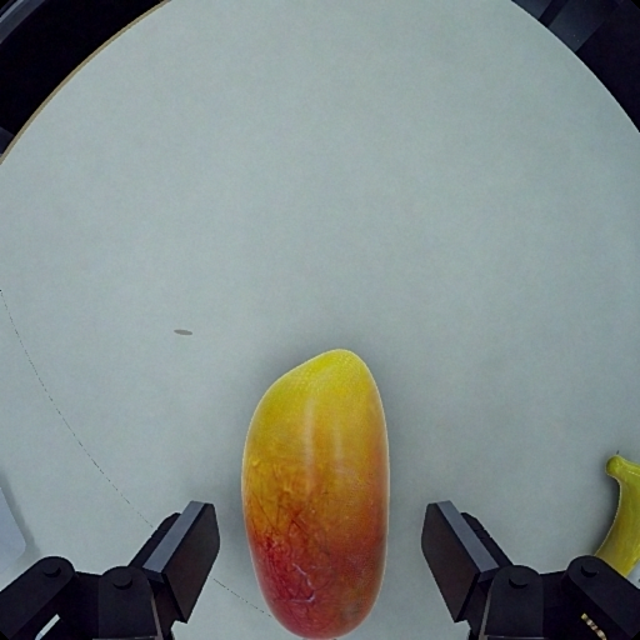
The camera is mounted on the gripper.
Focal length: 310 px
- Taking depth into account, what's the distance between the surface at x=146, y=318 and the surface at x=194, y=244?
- around 3.4 centimetres
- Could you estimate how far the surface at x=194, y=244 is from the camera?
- around 10.7 centimetres
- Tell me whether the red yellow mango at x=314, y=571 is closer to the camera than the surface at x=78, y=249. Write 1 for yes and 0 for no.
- 1
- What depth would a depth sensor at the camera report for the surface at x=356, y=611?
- around 6.6 centimetres
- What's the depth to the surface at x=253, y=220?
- around 10.7 centimetres
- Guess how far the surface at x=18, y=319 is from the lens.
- around 10.8 centimetres
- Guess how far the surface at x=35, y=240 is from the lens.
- around 10.8 centimetres
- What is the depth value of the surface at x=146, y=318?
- around 10.7 centimetres
